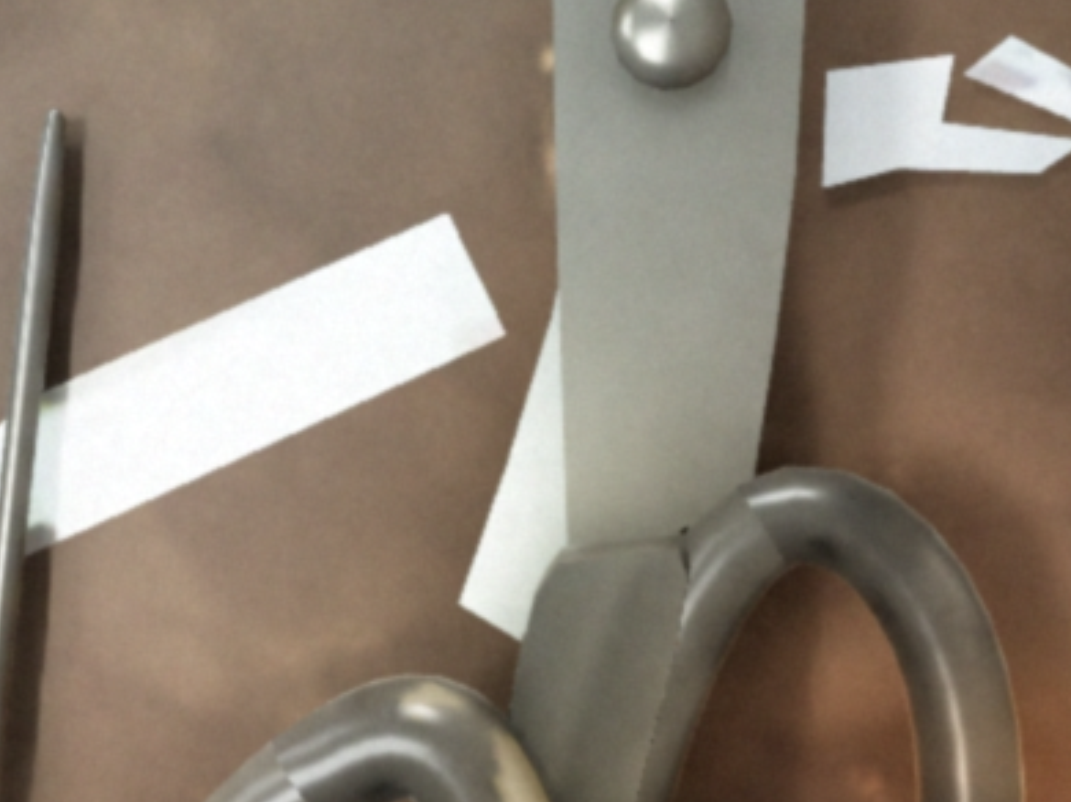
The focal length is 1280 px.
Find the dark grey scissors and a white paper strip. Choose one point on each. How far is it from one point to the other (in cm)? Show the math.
Dark grey scissors: pixel (679, 273), depth: about 11.0 cm
White paper strip: pixel (284, 363), depth: about 14.8 cm
Offset across the image: about 4.3 cm
Depth offset = 14.8 - 11.0 = 3.8 cm
Total distance = sqrt(offset across the image^2 + depth offset^2) = sqrt(4.3^2 + 3.8^2) = 5.7 cm
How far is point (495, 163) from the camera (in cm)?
14.7
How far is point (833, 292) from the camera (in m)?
0.148
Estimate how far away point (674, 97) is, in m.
0.109
